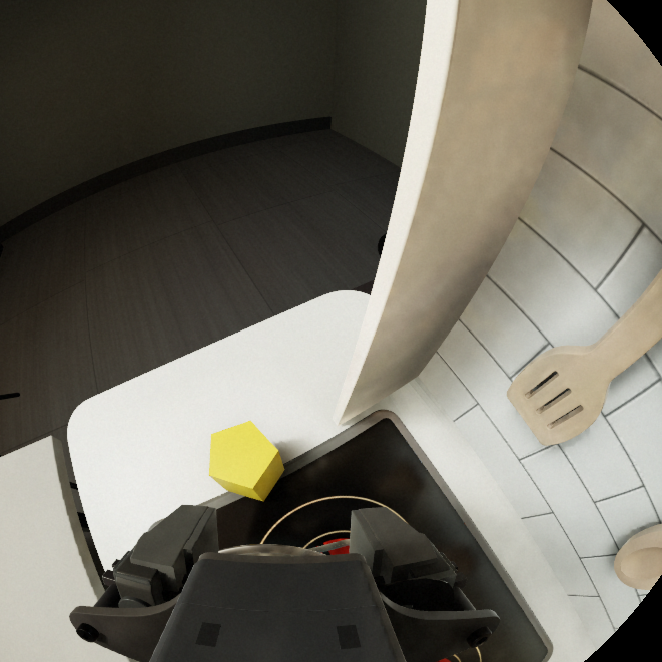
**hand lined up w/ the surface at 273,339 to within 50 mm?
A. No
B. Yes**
A.

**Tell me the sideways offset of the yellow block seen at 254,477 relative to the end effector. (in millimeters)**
Left: 16 mm

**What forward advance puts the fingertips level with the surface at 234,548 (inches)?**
0.7 in

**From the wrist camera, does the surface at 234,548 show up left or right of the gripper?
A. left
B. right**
A.

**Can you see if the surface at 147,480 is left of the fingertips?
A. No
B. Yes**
B.

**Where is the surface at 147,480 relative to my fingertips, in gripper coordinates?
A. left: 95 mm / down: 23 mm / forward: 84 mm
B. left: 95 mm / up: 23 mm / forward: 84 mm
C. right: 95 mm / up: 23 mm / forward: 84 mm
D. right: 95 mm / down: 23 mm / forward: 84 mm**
A.

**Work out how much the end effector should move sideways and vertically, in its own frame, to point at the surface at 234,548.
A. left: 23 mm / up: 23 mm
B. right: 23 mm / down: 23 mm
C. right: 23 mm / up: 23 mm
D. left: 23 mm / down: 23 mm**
D.

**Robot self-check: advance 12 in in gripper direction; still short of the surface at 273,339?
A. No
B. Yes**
A.

